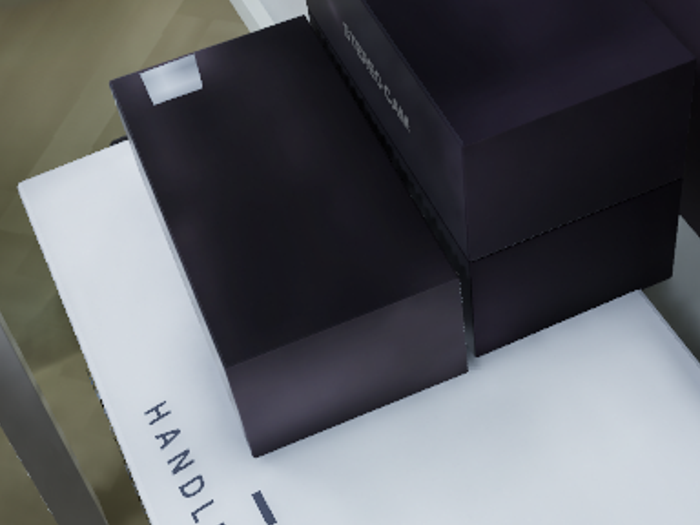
Along the optical axis, what's the offset from the spot at (257, 381) to the spot at (30, 436) in millimeters? Write numbers in words. Answer: five hundred eleven millimetres
From the camera, how far is the spot at (225, 514) in millimeters? Write numbers in words. Answer: six hundred nine millimetres
Give me the depth of the spot at (626, 195). [millimeters] Write numbers in words. Answer: six hundred one millimetres
Depth to the spot at (483, 39), please. [millimeters] Write numbers in words. Answer: five hundred seventy-four millimetres
What is the distance between the camera and the spot at (380, 53) in millimeters? Write numbers in words. Answer: six hundred three millimetres
Q: distance between the spot at (626, 195) and the spot at (257, 381) in millimeters? Write numbers in words. Answer: one hundred eighty-four millimetres
Looking at this photo, what's the depth of the spot at (447, 491) in millimeters? Write numbers in words. Answer: six hundred three millimetres
